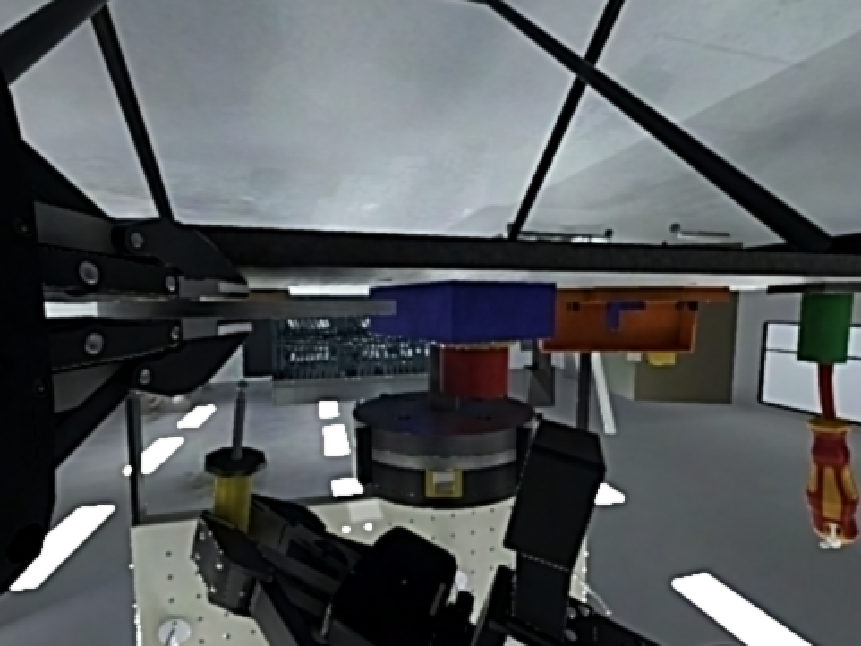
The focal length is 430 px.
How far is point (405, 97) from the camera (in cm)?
143.7
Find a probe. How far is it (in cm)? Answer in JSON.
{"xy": [233, 476], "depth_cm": 22.1}
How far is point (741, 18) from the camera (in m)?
1.049
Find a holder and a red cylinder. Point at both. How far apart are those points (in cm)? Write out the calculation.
Holder: pixel (836, 301), depth: about 32.1 cm
Red cylinder: pixel (482, 371), depth: about 29.4 cm
Difference across the image: about 27.5 cm
Depth difference = 32.1 - 29.4 = 2.7 cm
Total distance = sqrt(difference across the image^2 + depth difference^2) = sqrt(27.5^2 + 2.7^2) = 27.6 cm
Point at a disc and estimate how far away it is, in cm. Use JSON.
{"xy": [151, 310], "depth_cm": 14.1}
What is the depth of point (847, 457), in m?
0.335
